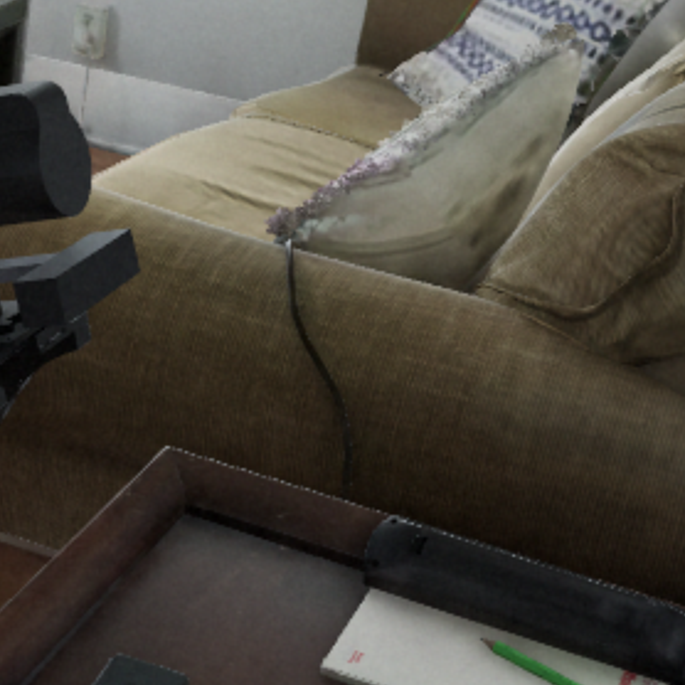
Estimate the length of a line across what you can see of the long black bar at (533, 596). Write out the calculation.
Actual size ≈ 4.8 cm
Edge pixels: (521, 635), (544, 562)
Apparent size = sqrt((544 - 521)^2 + (635 - 562)^2) = 77 px
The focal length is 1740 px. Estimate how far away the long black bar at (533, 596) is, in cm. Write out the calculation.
Depth = focal length * actual size / apparent size = 1740 * 4.8 / 77 = 108.5 cm
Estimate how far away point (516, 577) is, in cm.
107.2
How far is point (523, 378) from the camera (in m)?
1.357
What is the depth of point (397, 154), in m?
1.593
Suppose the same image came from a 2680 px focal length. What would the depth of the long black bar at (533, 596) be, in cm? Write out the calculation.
Depth = focal length * actual size / apparent size = 2680 * 4.8 / 77 = 167.1 cm
